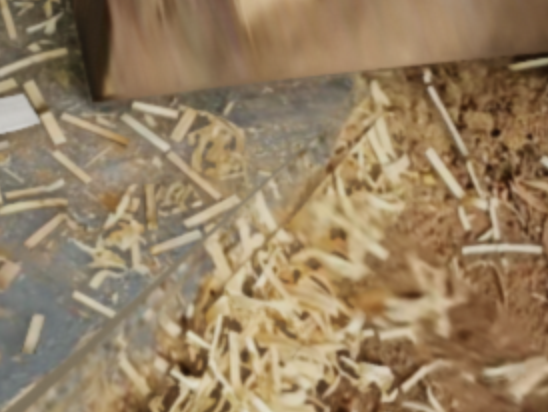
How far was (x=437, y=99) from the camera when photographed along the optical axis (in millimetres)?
744

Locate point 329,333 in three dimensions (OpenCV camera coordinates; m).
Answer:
(0.035, 0.080, 0.682)

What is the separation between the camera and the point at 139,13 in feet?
2.020

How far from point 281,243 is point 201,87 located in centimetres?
11.3

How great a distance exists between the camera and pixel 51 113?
666 millimetres

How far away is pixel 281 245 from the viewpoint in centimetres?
67.5

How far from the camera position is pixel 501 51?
755 millimetres

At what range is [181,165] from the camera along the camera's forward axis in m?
0.663

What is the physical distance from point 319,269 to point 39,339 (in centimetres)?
18.2

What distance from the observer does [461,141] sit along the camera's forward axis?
0.740m

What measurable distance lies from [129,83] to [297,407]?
0.731 feet

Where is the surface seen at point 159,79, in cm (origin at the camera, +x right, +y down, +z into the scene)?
(-7.1, -7.9, 67.6)

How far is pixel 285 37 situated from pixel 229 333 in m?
0.186

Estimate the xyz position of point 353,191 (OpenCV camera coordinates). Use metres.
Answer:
(0.052, -0.010, 0.705)

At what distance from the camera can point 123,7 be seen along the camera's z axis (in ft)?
1.994

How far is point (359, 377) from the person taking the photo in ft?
2.249

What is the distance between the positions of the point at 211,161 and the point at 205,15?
3.58 inches
